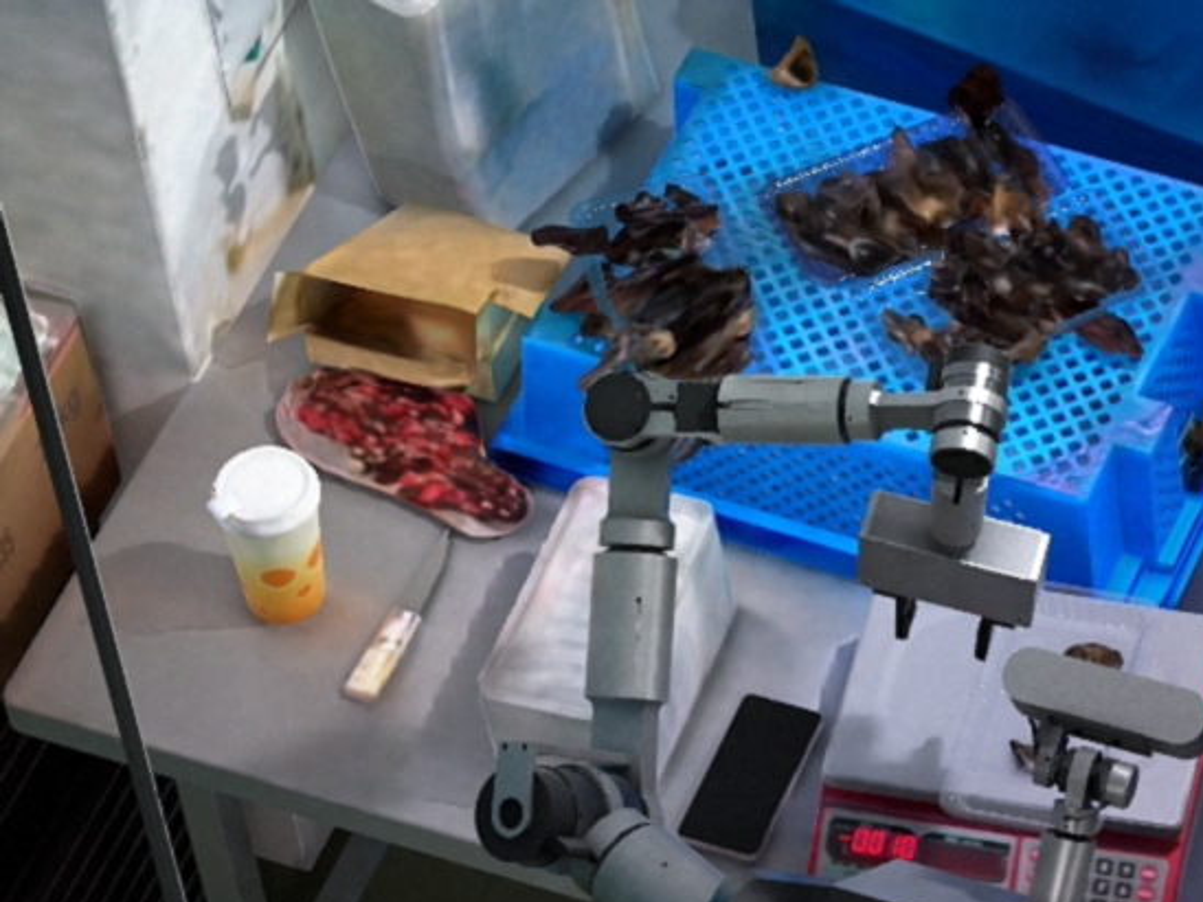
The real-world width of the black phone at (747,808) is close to 0.07 m.
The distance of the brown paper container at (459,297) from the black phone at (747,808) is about 0.55 m.
